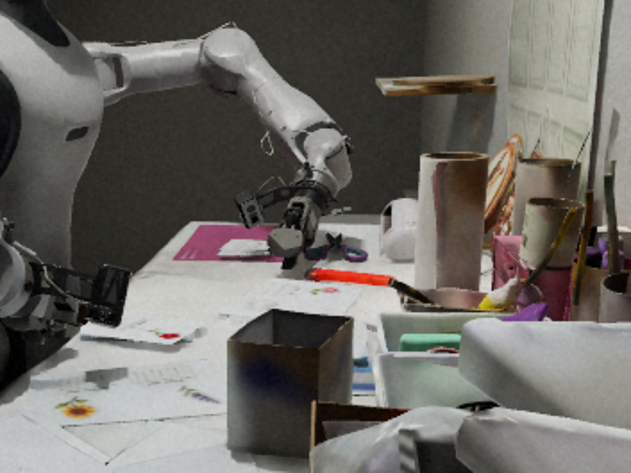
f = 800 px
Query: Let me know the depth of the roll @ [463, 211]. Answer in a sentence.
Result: From the lens, the roll @ [463, 211] is about 112.4 centimeters away.
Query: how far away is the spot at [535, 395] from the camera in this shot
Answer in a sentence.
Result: From where the picture was taken, the spot at [535, 395] is about 32.7 centimeters away.
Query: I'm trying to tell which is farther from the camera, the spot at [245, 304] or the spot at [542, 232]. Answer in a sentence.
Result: Of the spot at [245, 304] and the spot at [542, 232], the more distant from the viewpoint is the spot at [245, 304].
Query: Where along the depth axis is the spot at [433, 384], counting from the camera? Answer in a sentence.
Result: Along the camera's viewing axis, the spot at [433, 384] is 80.9 centimeters out.
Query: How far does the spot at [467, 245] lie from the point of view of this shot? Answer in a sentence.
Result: From where the picture was taken, the spot at [467, 245] is about 113.7 centimeters away.
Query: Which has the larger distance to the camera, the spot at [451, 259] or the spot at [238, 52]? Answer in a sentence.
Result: When the spot at [451, 259] and the spot at [238, 52] are compared by camera distance, the farther is the spot at [238, 52].
